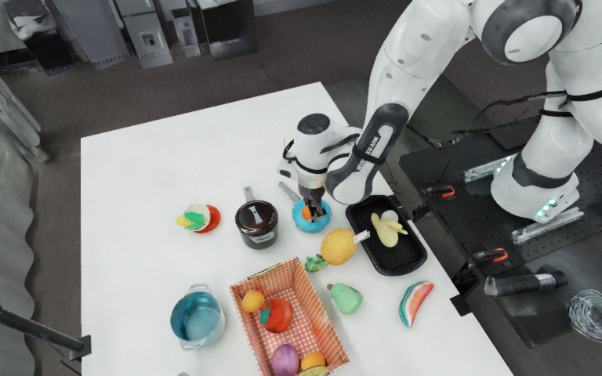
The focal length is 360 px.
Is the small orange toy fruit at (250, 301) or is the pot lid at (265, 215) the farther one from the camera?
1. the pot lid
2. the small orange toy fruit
1
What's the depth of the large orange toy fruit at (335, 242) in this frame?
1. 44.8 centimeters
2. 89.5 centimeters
2
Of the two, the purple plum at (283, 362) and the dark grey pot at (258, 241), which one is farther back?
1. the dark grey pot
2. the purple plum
1
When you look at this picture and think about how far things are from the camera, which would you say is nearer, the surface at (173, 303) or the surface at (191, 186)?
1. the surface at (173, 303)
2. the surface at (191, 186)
1
